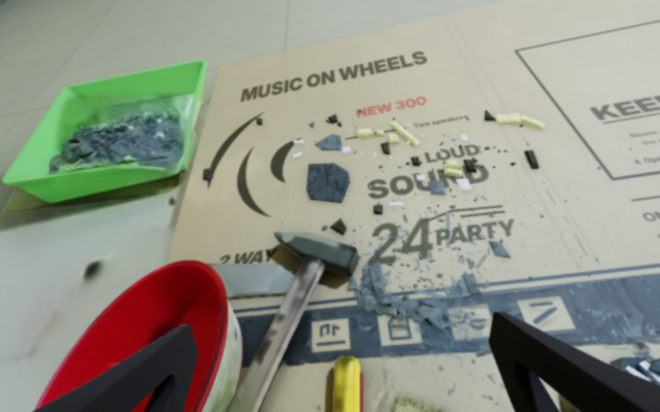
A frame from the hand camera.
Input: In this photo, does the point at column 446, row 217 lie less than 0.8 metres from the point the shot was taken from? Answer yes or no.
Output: yes
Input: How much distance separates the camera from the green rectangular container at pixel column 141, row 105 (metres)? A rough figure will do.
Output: 0.80
